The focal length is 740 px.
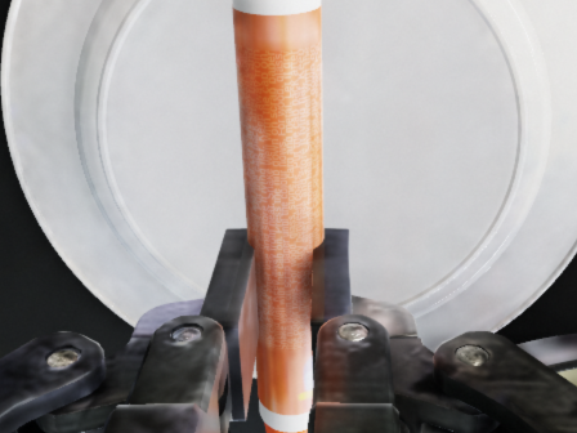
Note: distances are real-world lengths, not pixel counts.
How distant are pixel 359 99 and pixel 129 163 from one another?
0.072 m

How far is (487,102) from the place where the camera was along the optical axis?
0.209 m

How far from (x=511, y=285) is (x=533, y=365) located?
0.138 meters

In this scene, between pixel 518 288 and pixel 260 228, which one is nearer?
pixel 260 228

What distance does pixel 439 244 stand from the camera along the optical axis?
0.230 meters

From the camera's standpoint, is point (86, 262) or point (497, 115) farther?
point (86, 262)

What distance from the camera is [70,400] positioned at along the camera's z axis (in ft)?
0.373

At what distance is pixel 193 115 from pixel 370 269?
7.4 centimetres

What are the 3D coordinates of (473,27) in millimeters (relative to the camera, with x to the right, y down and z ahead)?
(51, -52, 200)

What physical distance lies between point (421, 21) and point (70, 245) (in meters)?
0.135

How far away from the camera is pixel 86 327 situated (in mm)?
269

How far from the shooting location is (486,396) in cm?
10.6

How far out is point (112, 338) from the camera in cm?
27.0

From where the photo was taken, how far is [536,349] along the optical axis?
0.207 meters

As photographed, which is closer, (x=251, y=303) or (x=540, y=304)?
(x=251, y=303)

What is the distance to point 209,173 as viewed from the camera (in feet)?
0.740

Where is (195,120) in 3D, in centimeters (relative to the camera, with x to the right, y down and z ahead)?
(-2.7, -2.8, 21.8)
